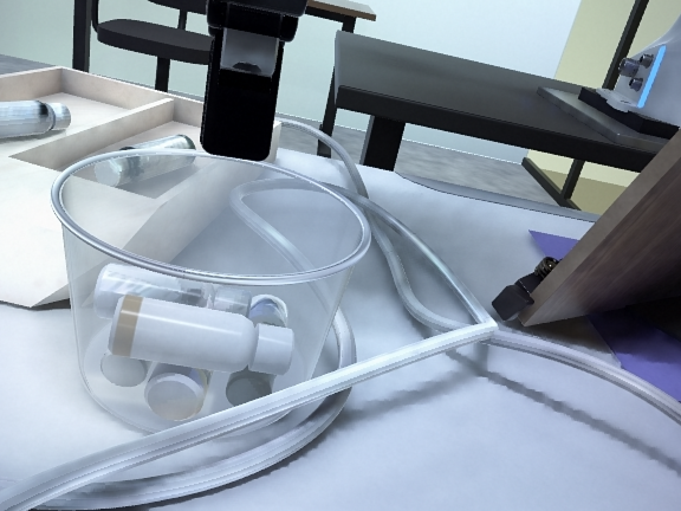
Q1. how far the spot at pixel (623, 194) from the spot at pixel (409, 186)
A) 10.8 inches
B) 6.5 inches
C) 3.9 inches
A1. A) 10.8 inches

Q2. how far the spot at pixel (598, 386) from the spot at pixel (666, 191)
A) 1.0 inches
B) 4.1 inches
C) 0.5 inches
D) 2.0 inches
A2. B) 4.1 inches

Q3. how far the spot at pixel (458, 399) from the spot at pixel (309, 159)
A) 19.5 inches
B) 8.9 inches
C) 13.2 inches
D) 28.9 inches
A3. C) 13.2 inches

